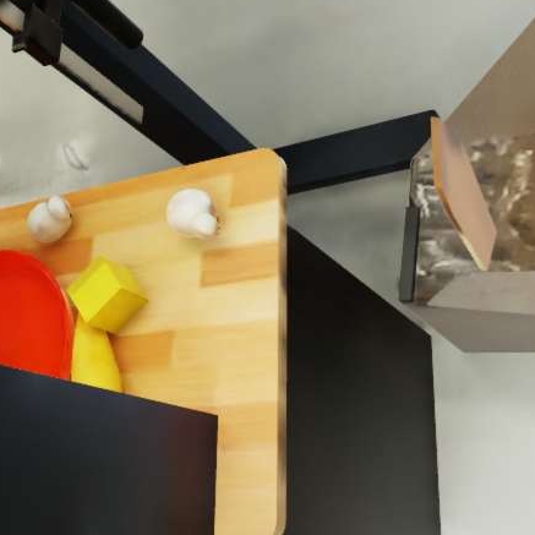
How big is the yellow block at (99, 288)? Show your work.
Physical size: about 5.1 cm
Opposite edges: (83, 272), (130, 319)
Size in pixels = sqrt((130 - 83)^2 + (319 - 272)^2) = 66 px
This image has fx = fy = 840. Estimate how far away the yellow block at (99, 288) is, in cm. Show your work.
Depth = focal length * physical size / size in pixels = 840 * 5.1 / 66 = 64.9 cm
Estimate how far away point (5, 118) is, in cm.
166.5
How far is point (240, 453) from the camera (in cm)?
57.8
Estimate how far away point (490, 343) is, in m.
1.010
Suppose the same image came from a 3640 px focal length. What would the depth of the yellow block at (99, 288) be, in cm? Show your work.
Depth = focal length * physical size / size in pixels = 3640 * 5.1 / 66 = 281.3 cm
